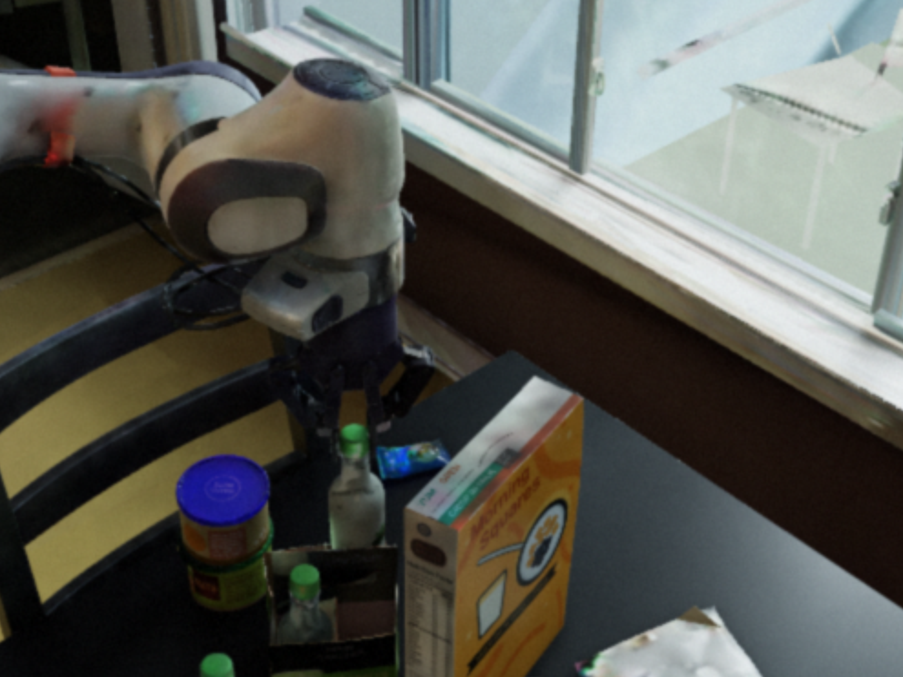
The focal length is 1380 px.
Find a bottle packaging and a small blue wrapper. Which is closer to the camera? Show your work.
Bottle packaging: at (363, 630), depth: about 125.1 cm
Small blue wrapper: at (411, 462), depth: about 150.2 cm
Compare the depths: 125.1 < 150.2
Answer: bottle packaging
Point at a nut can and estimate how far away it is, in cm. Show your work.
Pixel: (223, 499)
Edge pixels: (222, 454), (222, 565)
Apparent span = 565 - 454 = 111 px
Actual span: about 10.6 cm
Distance = focal length * actual span / apparent span = 1380 * 10.6 / 111 = 131.8 cm
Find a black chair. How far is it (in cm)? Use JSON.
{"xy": [134, 442], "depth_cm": 141.9}
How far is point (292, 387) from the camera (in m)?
1.103
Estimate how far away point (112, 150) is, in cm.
103.0
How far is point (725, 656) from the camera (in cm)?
127.4
